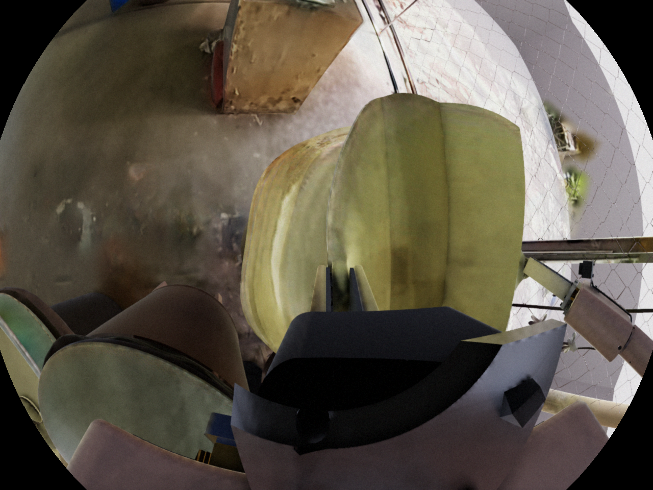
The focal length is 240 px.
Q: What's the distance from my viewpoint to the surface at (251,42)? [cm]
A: 54.3 cm
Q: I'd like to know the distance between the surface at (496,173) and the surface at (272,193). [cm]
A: 25.6 cm
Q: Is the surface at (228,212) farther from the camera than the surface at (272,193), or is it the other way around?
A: the surface at (228,212)
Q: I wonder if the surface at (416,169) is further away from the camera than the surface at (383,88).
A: no
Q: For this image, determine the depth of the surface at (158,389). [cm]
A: 19.5 cm
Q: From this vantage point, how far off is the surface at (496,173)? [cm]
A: 21.6 cm
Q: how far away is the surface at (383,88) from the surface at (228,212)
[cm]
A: 133.6 cm
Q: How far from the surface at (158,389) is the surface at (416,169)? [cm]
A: 38.3 cm
